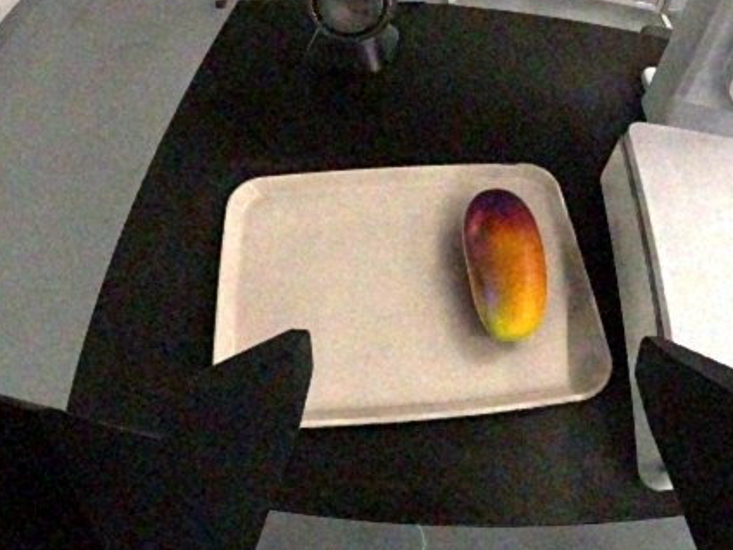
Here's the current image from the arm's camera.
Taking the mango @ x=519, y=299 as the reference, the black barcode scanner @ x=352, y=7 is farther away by 4.9 inches.
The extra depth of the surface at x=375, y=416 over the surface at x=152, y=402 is 11.5 inches.
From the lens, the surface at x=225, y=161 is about 19.9 inches away.
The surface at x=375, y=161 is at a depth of 19.5 inches.
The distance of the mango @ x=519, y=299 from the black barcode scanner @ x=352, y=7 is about 13.4 inches.
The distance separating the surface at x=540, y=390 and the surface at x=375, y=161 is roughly 10.5 inches.
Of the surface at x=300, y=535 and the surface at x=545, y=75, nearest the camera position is the surface at x=545, y=75.
